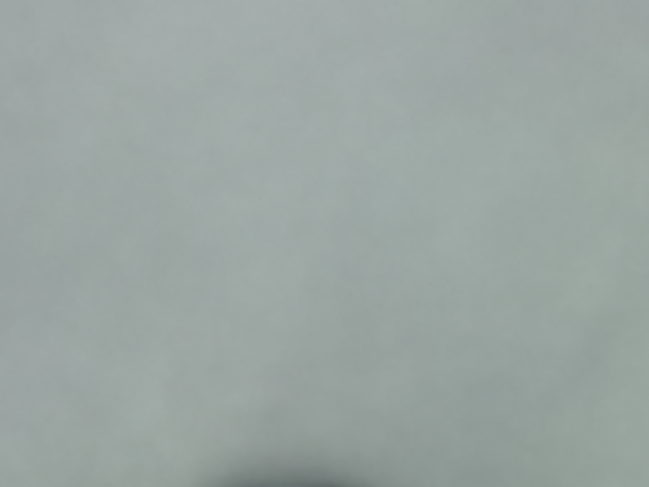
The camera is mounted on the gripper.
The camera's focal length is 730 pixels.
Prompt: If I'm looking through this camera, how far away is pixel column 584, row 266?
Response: 20.4 centimeters.

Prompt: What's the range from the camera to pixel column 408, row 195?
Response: 19.9 centimeters.

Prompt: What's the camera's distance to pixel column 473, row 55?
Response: 19.2 centimeters.

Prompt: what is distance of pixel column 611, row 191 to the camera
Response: 19.9 centimeters.

